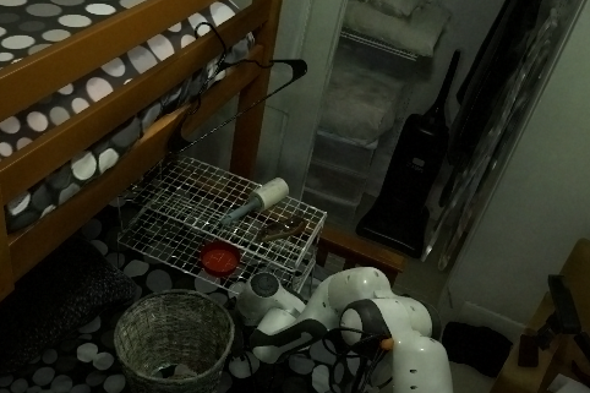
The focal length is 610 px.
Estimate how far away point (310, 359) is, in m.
1.773
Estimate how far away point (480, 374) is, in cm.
279.6
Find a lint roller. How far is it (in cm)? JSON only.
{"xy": [263, 200], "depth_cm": 167.3}
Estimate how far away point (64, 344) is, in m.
1.657
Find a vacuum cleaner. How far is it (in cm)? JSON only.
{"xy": [415, 159], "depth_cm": 325.1}
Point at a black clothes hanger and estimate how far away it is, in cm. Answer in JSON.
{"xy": [299, 66], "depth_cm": 151.8}
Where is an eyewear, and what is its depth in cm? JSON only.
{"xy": [273, 232], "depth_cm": 162.0}
